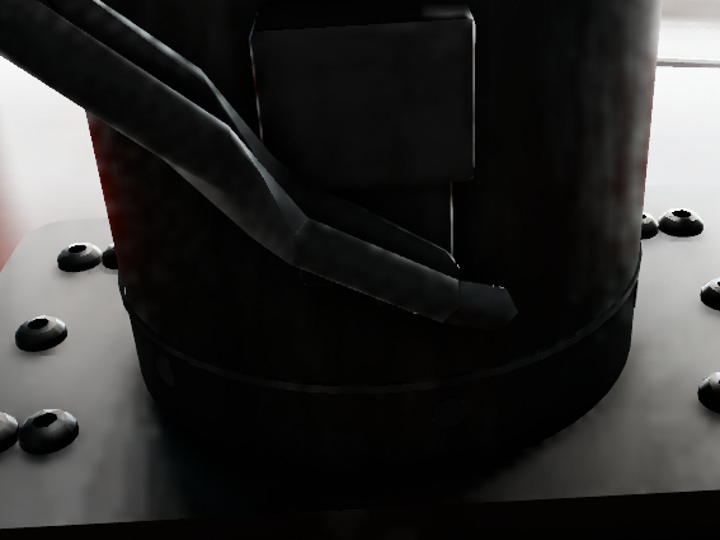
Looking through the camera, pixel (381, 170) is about 7 centimetres away.
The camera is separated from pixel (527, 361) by 9 centimetres.
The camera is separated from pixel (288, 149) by 7 centimetres.
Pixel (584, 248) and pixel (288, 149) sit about 3 centimetres from each other.
